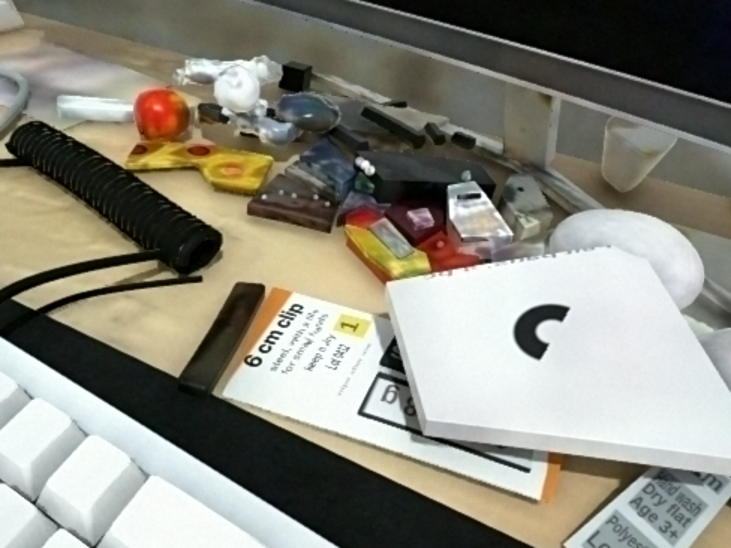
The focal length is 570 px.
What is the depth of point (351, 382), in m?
0.21
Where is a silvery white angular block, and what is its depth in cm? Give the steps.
Position in the image: (475, 213)
Edges: (448, 237), (492, 205)
Size in pixels = sqrt((492 - 448)**2 + (237 - 205)**2) = 54 px
Real size ~ 2.7 cm
Depth = focal length * real size / size in pixels = 570 * 2.7 / 54 = 28.5 cm
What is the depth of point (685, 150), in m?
0.50
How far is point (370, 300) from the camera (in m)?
0.26
